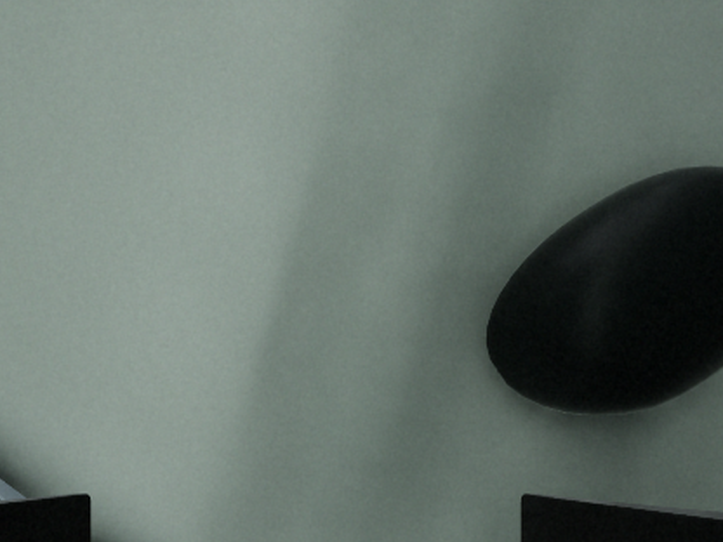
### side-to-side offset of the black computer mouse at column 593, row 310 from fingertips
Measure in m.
right: 0.077

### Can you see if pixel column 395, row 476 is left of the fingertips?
no

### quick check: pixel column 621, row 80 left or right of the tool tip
right

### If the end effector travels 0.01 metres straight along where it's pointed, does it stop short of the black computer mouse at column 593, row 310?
yes

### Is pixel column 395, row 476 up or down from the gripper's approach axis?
down

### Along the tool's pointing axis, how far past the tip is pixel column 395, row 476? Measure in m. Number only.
0.064

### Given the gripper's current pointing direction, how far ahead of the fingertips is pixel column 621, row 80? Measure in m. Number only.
0.062

